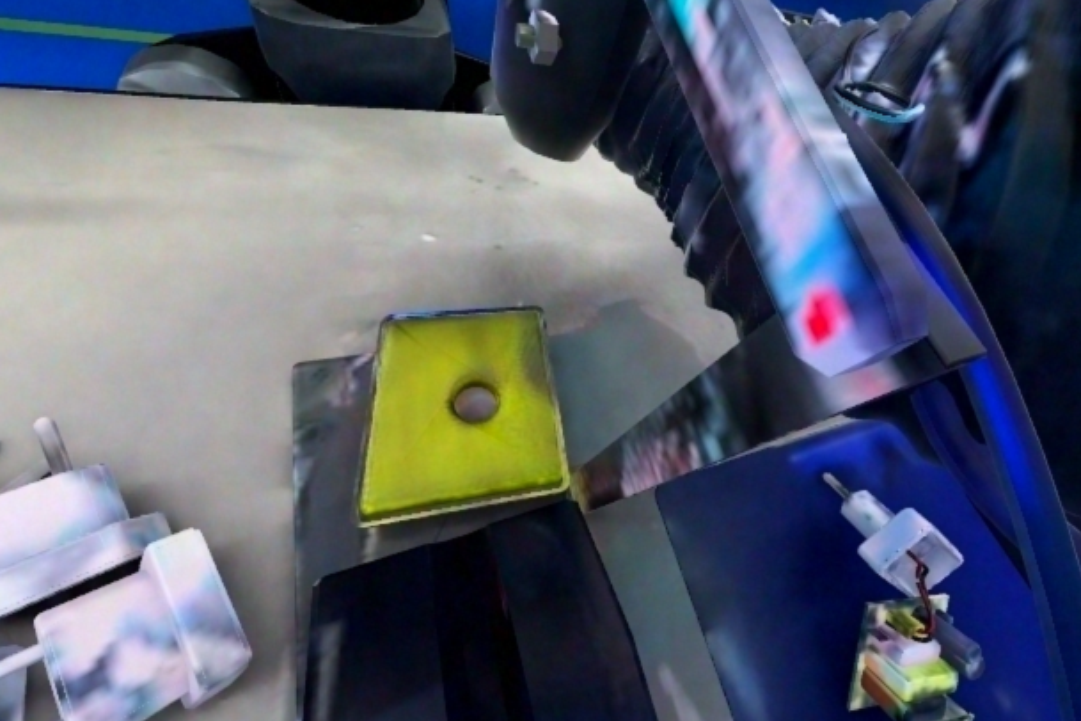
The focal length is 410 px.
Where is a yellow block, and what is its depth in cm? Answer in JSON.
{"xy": [414, 375], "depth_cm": 15.0}
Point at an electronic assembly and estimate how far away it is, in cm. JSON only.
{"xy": [895, 677], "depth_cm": 15.2}
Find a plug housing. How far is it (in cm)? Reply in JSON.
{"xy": [89, 668], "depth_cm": 9.8}
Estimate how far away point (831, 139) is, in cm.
4.4
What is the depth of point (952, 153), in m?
0.062
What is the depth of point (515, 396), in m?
0.157
